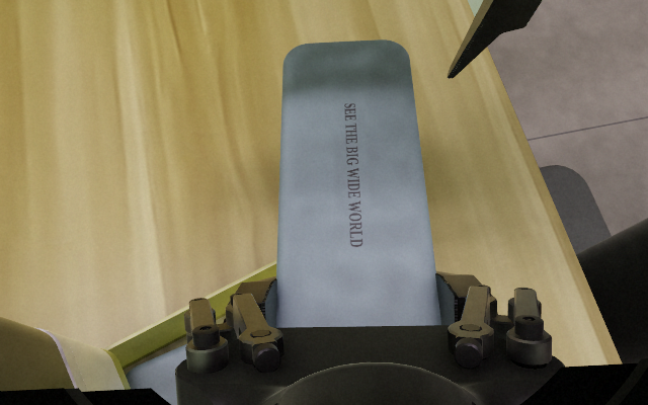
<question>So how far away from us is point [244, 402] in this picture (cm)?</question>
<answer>11</answer>
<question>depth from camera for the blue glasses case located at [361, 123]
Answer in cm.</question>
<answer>25</answer>
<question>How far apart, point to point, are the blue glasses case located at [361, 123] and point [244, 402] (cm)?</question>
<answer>16</answer>
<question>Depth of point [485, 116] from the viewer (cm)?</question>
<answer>42</answer>
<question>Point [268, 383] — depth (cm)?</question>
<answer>12</answer>
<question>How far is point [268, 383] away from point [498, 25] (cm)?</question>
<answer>13</answer>
